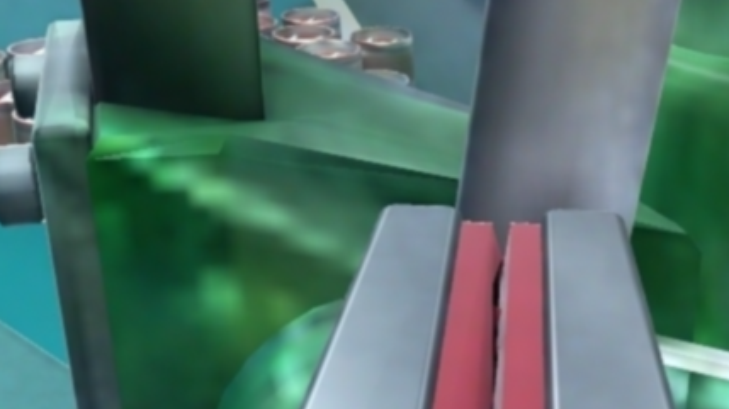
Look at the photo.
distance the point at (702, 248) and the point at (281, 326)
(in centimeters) 7.0
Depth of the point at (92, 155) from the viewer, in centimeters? 14.2
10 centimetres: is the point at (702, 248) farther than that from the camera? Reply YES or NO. YES
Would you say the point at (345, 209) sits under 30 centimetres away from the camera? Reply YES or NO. YES
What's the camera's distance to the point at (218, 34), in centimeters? 15.4
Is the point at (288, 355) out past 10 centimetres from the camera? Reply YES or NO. YES
